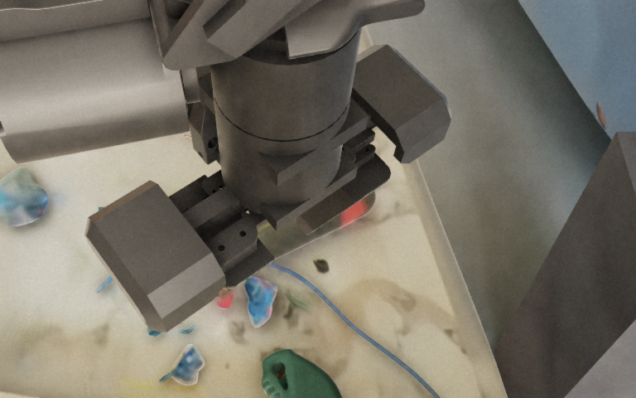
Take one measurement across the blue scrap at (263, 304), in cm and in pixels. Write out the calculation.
Real size ≈ 3.3 cm
Endpoints: (259, 277), (266, 321)
Size in pixels = sqrt((266 - 259)^2 + (321 - 277)^2) = 45 px
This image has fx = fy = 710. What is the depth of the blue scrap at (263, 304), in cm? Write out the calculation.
Distance = focal length * real size / size in pixels = 710 * 3.3 / 45 = 52.1 cm
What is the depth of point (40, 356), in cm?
49.5
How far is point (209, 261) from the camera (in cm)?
31.4
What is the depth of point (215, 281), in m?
0.316
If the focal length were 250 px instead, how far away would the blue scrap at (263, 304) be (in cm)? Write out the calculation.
Distance = focal length * real size / size in pixels = 250 * 3.3 / 45 = 18.3 cm
